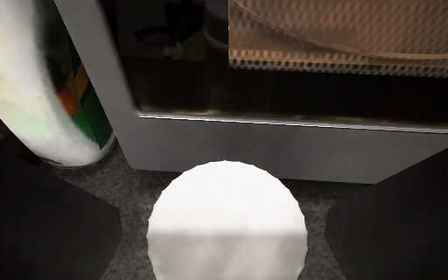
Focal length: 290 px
Query: Aligning with the point at (59, 130). Lateral correction? Vertical correction, in cm? Tell me briefly.
Result: Approximately 11 cm left and 0 cm up.
Query: how far r the fingers from the point at (81, 92)
Give it in cm. Tell me briefly.
Result: The gap is 14 cm.
Query: How far must I push the gripper forward so the fingertips line up with the point at (417, 154), in cm? Tell me briefly.
Result: Roughly 7 cm.
Query: How far left or right of the fingertips is the point at (417, 154), in cm? Tell me briefly.
Result: Just about 11 cm right.
Query: fingertips to the point at (59, 130), forward component along the gripper's pointing direction only, in cm? Tell me briefly.
Result: The point at (59, 130) is 9 cm ahead.
